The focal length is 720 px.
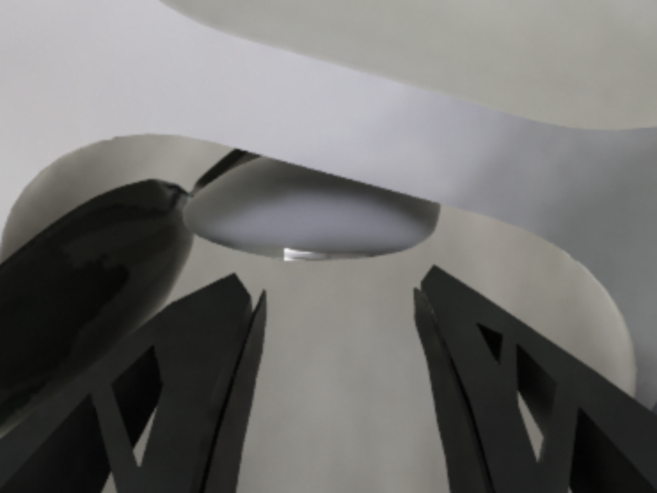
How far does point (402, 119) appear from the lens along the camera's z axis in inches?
2.59

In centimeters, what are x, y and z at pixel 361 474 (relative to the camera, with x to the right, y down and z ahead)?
(0.6, 4.0, 13.1)

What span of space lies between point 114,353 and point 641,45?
68 millimetres

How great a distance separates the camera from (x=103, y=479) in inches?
3.16

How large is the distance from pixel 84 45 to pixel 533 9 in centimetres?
6.3

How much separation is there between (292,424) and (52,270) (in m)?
0.068

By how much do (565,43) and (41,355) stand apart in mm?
71

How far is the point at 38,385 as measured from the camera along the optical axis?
84 mm

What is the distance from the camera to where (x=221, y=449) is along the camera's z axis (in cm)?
7.3

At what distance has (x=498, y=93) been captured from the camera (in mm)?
67

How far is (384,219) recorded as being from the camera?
6.8 centimetres

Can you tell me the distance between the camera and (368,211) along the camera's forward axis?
0.069m

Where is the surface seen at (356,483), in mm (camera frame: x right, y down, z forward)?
(5, 41, 130)

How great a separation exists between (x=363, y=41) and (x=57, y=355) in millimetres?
50

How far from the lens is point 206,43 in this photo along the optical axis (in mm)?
63

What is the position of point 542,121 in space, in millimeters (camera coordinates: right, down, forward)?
(20, -12, 65)

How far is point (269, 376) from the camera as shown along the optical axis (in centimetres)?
14.4

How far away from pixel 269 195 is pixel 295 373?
8.3 cm
